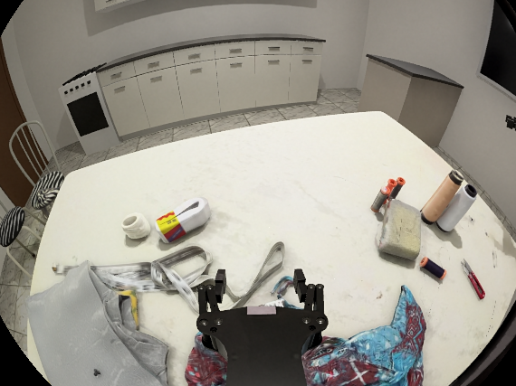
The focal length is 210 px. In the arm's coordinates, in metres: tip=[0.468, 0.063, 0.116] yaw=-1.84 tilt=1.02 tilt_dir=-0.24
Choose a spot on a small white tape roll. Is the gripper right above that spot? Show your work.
Small white tape roll: at (139, 228)
Where the gripper would land: (261, 301)
Gap right in the picture ≈ -0.212 m
Gap up in the picture ≈ 0.103 m
Picture right, in the arm's axes = (cos(yaw), sin(yaw)) = (cos(-1.84), sin(-1.84)) = (-0.266, -0.964)
Picture up, in the arm's axes = (-sin(yaw), cos(yaw)) = (0.964, -0.266)
Move = gap right × picture right + gap up × picture up = -0.212 × (-0.266, -0.964) + 0.103 × (0.964, -0.266) = (0.156, 0.177) m
Goal = tip + move = (0.468, 0.063) + (0.156, 0.177) = (0.624, 0.240) m
Distance to move = √(0.156² + 0.177²) = 0.236 m
Lined up (within 0.02 m)? 0.236 ≥ 0.02, so no
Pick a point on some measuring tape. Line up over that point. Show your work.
Measuring tape: at (194, 278)
Where the gripper would land: (261, 301)
Gap right in the picture ≈ -0.099 m
Gap up in the picture ≈ 0.030 m
Picture right, in the arm's axes = (cos(yaw), sin(yaw)) = (cos(-1.84), sin(-1.84)) = (-0.266, -0.964)
Picture up, in the arm's axes = (-sin(yaw), cos(yaw)) = (0.964, -0.266)
Move = gap right × picture right + gap up × picture up = -0.099 × (-0.266, -0.964) + 0.030 × (0.964, -0.266) = (0.055, 0.087) m
Goal = tip + move = (0.468, 0.063) + (0.055, 0.087) = (0.523, 0.150) m
Distance to move = √(0.055² + 0.087²) = 0.103 m
Already lined up (within 0.02 m)? 0.103 ≥ 0.02, so no
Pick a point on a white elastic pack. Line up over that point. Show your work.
White elastic pack: at (179, 225)
Where the gripper would land: (261, 301)
Gap right in the picture ≈ -0.133 m
Gap up in the picture ≈ 0.112 m
Picture right, in the arm's axes = (cos(yaw), sin(yaw)) = (cos(-1.84), sin(-1.84)) = (-0.266, -0.964)
Picture up, in the arm's axes = (-sin(yaw), cos(yaw)) = (0.964, -0.266)
Move = gap right × picture right + gap up × picture up = -0.133 × (-0.266, -0.964) + 0.112 × (0.964, -0.266) = (0.143, 0.098) m
Goal = tip + move = (0.468, 0.063) + (0.143, 0.098) = (0.611, 0.161) m
Distance to move = √(0.143² + 0.098²) = 0.173 m
Already lined up (within 0.02 m)? 0.173 ≥ 0.02, so no
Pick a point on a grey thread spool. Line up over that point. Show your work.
Grey thread spool: at (380, 199)
Where the gripper would land: (261, 301)
Gap right in the picture ≈ 0.228 m
Gap up in the picture ≈ 0.153 m
Picture right, in the arm's axes = (cos(yaw), sin(yaw)) = (cos(-1.84), sin(-1.84)) = (-0.266, -0.964)
Picture up, in the arm's axes = (-sin(yaw), cos(yaw)) = (0.964, -0.266)
Move = gap right × picture right + gap up × picture up = 0.228 × (-0.266, -0.964) + 0.153 × (0.964, -0.266) = (0.087, -0.260) m
Goal = tip + move = (0.468, 0.063) + (0.087, -0.260) = (0.555, -0.197) m
Distance to move = √(0.087² + (-0.260)²) = 0.274 m
Already lined up (within 0.02 m)? 0.274 ≥ 0.02, so no
